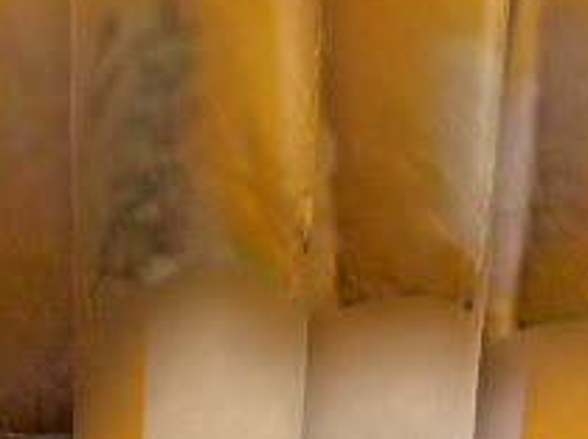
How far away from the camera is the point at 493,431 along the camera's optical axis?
457 millimetres

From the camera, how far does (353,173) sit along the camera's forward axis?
39.8 cm

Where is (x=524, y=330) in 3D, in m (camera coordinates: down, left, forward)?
(0.043, -0.090, 0.445)

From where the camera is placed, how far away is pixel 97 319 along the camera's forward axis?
0.393 meters

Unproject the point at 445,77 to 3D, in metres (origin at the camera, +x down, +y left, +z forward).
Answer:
(-0.052, -0.055, 0.397)

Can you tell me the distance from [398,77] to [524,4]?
6.6 cm

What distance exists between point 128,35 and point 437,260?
5.65 inches

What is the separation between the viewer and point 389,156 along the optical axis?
398mm

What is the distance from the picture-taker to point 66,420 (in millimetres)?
453

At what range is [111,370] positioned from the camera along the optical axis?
0.391 m

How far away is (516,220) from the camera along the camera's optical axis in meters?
0.438

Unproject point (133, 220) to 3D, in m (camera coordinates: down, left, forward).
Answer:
(0.001, 0.056, 0.373)

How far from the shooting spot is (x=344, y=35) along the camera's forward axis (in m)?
0.389

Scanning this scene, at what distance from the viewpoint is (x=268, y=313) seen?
390 mm
